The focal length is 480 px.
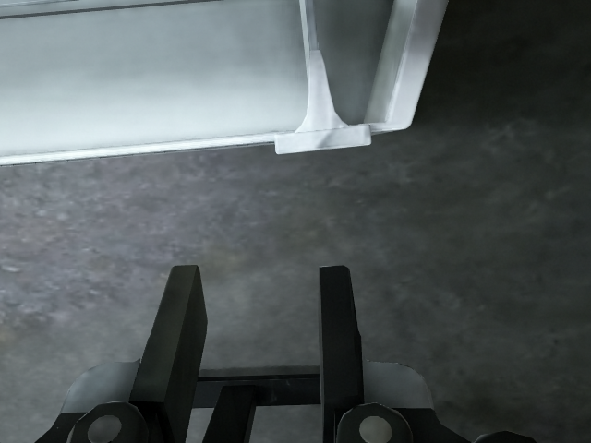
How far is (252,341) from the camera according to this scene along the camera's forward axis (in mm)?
1203

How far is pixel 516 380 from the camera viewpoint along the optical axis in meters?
1.210

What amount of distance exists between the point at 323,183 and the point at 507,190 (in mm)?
437

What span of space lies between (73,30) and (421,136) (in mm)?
965

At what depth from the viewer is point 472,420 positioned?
4.026 ft

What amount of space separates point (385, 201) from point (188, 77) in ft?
3.048

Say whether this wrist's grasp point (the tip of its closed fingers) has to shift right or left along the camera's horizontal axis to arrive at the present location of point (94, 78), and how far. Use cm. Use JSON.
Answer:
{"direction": "left", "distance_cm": 10.0}

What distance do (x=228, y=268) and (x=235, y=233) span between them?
0.283 ft

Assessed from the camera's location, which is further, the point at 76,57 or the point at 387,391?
the point at 76,57

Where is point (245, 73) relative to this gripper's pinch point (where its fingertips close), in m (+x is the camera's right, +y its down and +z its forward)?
(-0.019, -0.098, 0.140)

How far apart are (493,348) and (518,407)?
174mm

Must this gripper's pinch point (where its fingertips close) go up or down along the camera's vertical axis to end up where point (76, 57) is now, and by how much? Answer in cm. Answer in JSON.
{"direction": "up", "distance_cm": 10.6}

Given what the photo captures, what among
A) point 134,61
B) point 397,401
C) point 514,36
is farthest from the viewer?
point 514,36

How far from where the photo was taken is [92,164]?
1.144m

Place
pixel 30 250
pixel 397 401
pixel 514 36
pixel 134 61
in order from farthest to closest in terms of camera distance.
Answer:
pixel 30 250 → pixel 514 36 → pixel 134 61 → pixel 397 401

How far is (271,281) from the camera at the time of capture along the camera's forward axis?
3.872 ft

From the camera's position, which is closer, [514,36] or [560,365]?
[514,36]

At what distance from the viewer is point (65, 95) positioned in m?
0.263

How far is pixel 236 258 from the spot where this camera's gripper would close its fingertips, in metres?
1.064

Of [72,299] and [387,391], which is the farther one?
[72,299]

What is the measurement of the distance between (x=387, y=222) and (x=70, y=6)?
3.177ft

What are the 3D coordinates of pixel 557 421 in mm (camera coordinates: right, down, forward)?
(668, 510, 1225)

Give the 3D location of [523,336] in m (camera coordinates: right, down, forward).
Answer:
(0.565, 0.285, 1.193)

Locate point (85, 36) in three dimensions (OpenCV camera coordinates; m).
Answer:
(-0.112, -0.099, 0.258)

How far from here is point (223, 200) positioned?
1.152 m

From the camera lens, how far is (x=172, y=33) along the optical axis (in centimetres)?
25.7

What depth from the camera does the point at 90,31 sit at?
10.15 inches
